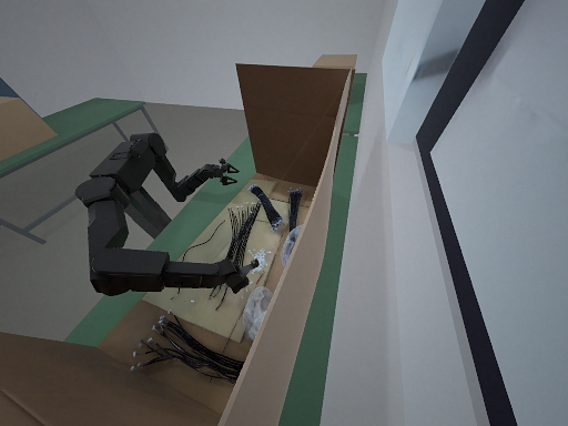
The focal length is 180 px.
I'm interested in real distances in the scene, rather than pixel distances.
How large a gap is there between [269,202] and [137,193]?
0.724 m

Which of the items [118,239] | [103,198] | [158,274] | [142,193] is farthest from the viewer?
[142,193]

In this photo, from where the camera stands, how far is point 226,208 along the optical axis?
1.128 metres

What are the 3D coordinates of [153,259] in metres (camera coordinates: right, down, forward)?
(-0.381, 0.135, 0.531)

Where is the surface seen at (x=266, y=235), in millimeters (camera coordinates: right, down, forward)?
(-93, 123, 979)

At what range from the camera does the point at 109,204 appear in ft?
2.118

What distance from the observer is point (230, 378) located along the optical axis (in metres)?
0.611

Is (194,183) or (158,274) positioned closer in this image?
(158,274)

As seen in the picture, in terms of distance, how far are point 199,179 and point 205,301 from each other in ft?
2.376

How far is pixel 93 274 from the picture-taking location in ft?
1.544

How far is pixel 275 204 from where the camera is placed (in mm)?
1124

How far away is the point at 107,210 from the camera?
0.626 metres

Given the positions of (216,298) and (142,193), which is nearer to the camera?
(216,298)

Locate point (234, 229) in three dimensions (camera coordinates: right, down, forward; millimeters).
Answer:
(-275, 90, 1011)

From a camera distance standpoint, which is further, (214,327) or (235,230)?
(235,230)

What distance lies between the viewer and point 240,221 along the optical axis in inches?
41.18

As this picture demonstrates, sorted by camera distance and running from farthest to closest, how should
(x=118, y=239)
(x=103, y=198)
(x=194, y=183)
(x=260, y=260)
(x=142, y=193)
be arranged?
(x=194, y=183)
(x=142, y=193)
(x=260, y=260)
(x=103, y=198)
(x=118, y=239)

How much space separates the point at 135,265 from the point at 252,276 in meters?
0.452

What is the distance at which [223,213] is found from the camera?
1.099 meters

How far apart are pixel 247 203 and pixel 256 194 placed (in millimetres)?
79

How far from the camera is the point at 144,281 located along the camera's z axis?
0.509 metres

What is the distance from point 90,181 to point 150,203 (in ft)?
1.258

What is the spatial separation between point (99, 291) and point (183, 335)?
13.54 inches
